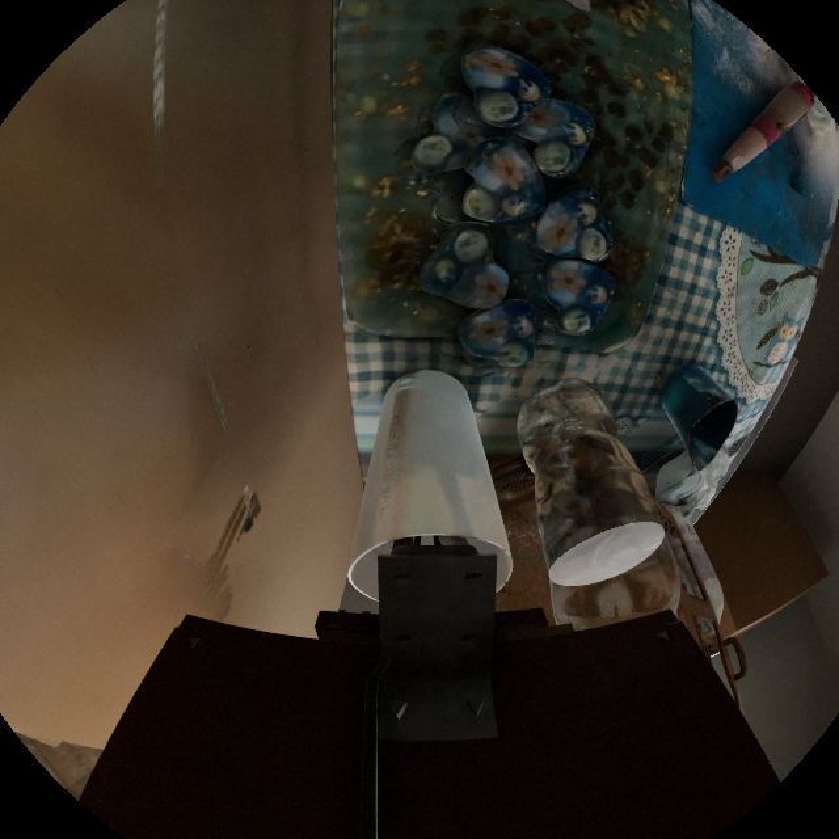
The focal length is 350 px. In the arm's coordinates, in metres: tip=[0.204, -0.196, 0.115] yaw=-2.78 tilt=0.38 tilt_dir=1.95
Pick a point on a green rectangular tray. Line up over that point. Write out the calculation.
Green rectangular tray: at (649, 108)
Where the gripper would land: (424, 429)
Error right in the image ≈ 0.130 m
Error up in the image ≈ 0.222 m
Image right, in the arm's axes = (cos(yaw), sin(yaw)) = (cos(-2.78), sin(-2.78)) = (-0.935, -0.354)
Image up, in the arm's axes = (-sin(yaw), cos(yaw)) = (0.354, -0.935)
Move = error right · image right + error up · image up = 0.130 · (-0.935, -0.354) + 0.222 · (0.354, -0.935) = (-0.043, -0.254) m
Target = tip + move = (0.204, -0.196) + (-0.043, -0.254) = (0.161, -0.450) m
Distance to move = √((-0.043)² + (-0.254)²) = 0.258 m
Lined up already (within 0.02 m)? 0.258 ≥ 0.02, so no
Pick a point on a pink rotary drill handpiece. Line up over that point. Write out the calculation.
Pink rotary drill handpiece: at (722, 169)
Where the gripper would land: (424, 429)
Error right in the image ≈ 0.189 m
Error up in the image ≈ 0.200 m
Image right, in the arm's axes = (cos(yaw), sin(yaw)) = (cos(-2.78), sin(-2.78)) = (-0.935, -0.354)
Image up, in the arm's axes = (-sin(yaw), cos(yaw)) = (0.354, -0.935)
Move = error right · image right + error up · image up = 0.189 · (-0.935, -0.354) + 0.200 · (0.354, -0.935) = (-0.106, -0.254) m
Target = tip + move = (0.204, -0.196) + (-0.106, -0.254) = (0.098, -0.450) m
Distance to move = √((-0.106)² + (-0.254)²) = 0.275 m
Lined up already (within 0.02 m)? 0.275 ≥ 0.02, so no
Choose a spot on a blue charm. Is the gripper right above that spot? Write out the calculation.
Blue charm: at (506, 188)
Where the gripper would land: (424, 429)
Error right in the image ≈ 0.042 m
Error up in the image ≈ 0.151 m
Image right, in the arm's axes = (cos(yaw), sin(yaw)) = (cos(-2.78), sin(-2.78)) = (-0.935, -0.354)
Image up, in the arm's axes = (-sin(yaw), cos(yaw)) = (0.354, -0.935)
Move = error right · image right + error up · image up = 0.042 · (-0.935, -0.354) + 0.151 · (0.354, -0.935) = (0.014, -0.156) m
Target = tip + move = (0.204, -0.196) + (0.014, -0.156) = (0.218, -0.352) m
Distance to move = √(0.014² + (-0.156)²) = 0.157 m
Lined up (within 0.02 m)? 0.157 ≥ 0.02, so no
